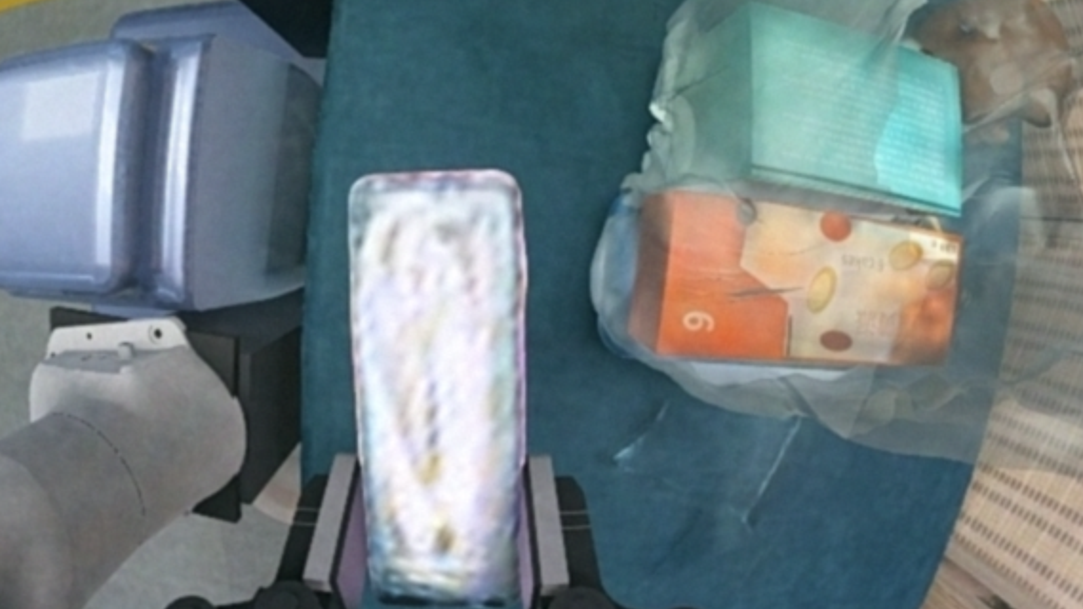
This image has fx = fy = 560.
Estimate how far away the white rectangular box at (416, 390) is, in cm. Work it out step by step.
Physical size ≈ 3.5 cm
Edges: (356, 392), (524, 388)
Size in the image = √((524 - 356)² + (392 - 388)²) = 168 px
Depth = focal length × physical size / size in the image = 560 × 3.5 / 168 = 11.7 cm
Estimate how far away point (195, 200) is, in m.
0.46
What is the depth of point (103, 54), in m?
0.35
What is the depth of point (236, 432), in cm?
41.8
